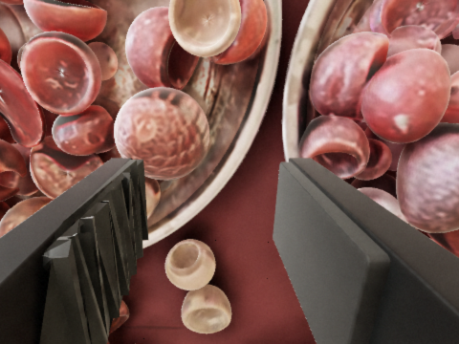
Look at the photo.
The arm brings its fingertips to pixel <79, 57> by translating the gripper 6.6cm left, 4.8cm up and 6.5cm forward.
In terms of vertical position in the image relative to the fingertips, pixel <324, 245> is further down.
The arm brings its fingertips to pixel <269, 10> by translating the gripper 3.0cm right, 7.1cm up and 7.7cm forward.
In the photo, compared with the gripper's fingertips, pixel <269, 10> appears higher.
